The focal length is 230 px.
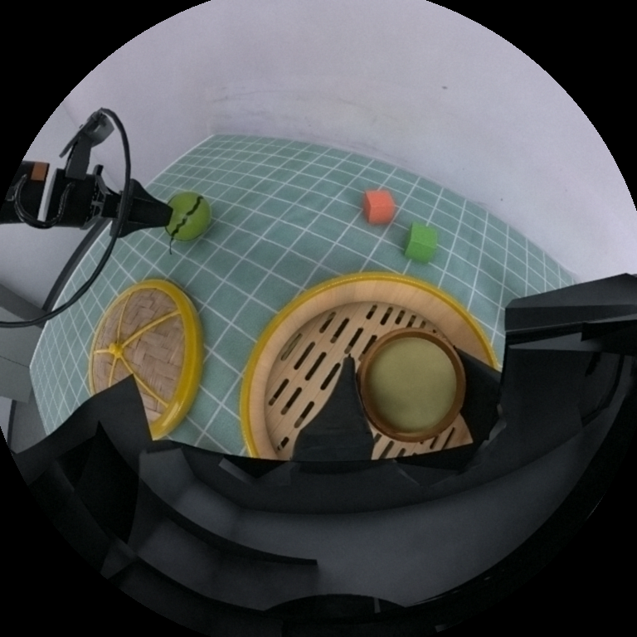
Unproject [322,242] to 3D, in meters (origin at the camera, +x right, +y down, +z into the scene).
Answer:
(0.005, -0.098, 0.288)

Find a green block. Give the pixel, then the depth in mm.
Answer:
(421, 234), 247 mm

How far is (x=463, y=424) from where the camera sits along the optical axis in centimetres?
18.1

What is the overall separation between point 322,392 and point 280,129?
54.7 cm

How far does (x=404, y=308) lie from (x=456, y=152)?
30.1 centimetres

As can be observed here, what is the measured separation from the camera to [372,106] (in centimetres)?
27.0

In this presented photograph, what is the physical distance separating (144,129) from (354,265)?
1138 mm

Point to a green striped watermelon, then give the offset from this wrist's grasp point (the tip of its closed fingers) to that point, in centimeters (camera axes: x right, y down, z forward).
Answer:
(187, 226), offset (-22.5, -15.1, 12.7)

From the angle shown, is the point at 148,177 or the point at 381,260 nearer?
the point at 381,260

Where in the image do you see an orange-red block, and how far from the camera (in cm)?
(378, 201), 26.9 cm

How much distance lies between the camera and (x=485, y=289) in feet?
0.831

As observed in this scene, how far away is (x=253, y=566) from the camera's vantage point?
0.9 centimetres

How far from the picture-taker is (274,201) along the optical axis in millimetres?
325

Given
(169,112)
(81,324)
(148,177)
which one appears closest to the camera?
(81,324)

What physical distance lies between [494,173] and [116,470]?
46.1 centimetres

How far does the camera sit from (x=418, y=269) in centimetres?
26.7

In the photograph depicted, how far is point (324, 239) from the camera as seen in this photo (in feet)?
0.950

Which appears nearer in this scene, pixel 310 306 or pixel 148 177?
pixel 310 306

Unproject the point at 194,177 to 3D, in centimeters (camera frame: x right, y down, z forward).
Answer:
(-26.7, -30.4, 38.3)

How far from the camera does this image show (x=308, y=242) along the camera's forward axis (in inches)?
11.38
